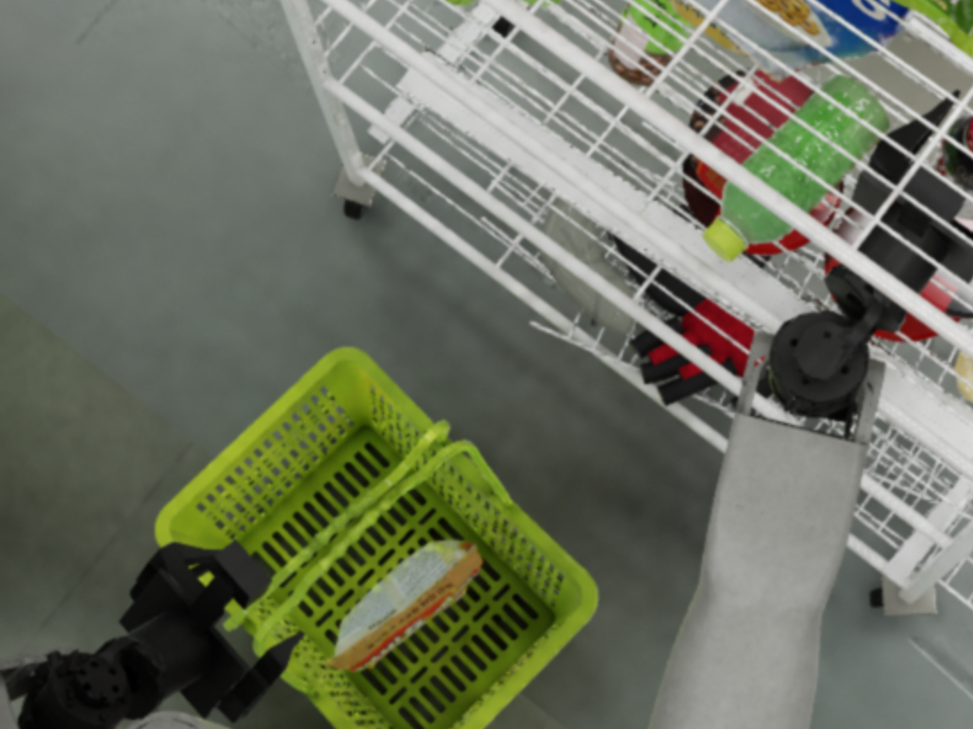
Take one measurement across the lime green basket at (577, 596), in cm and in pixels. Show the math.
True span: about 34.9 cm
Edges: (243, 430), (512, 698)
Span in the image = sqrt((512 - 243)^2 + (698 - 430)^2) = 380 px
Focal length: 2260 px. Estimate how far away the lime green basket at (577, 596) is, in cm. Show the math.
Depth = focal length * true span / span in the image = 2260 * 34.9 / 380 = 207.6 cm
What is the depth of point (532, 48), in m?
2.40
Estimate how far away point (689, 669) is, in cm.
148.6
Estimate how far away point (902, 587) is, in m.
2.14
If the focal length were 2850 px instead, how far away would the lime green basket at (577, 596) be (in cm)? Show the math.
Depth = focal length * true span / span in the image = 2850 * 34.9 / 380 = 261.8 cm
